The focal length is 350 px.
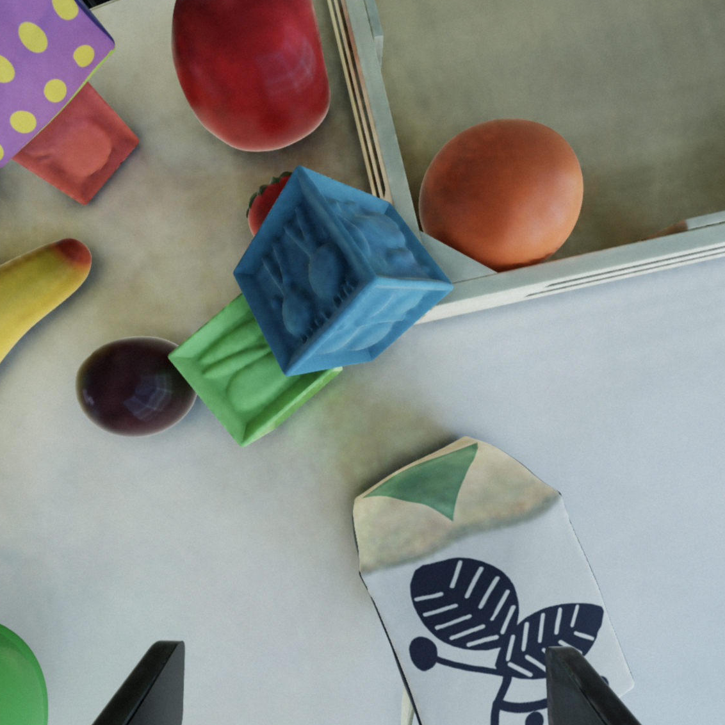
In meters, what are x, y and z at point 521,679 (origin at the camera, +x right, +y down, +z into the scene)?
(0.053, 0.107, 0.124)

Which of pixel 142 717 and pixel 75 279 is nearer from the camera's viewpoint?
pixel 142 717

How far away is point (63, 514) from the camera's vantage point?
0.659 ft

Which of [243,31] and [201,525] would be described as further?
[201,525]

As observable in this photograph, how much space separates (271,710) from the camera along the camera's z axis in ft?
0.653

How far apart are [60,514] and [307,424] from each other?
0.508ft

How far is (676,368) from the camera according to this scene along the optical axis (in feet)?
0.688

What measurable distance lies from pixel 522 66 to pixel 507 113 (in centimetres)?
3.2

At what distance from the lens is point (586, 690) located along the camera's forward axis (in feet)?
0.244

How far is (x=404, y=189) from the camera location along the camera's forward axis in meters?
0.156

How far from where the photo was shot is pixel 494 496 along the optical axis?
137 millimetres

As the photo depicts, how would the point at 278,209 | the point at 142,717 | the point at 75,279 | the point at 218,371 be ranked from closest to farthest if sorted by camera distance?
the point at 142,717 < the point at 278,209 < the point at 218,371 < the point at 75,279

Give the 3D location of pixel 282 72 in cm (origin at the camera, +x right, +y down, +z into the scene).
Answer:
(-3.6, -13.2, 15.0)

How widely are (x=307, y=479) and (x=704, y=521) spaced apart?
0.741 feet

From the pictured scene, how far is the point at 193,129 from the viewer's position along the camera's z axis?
21.1cm

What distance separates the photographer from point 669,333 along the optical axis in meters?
0.210

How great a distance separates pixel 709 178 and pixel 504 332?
0.494 feet
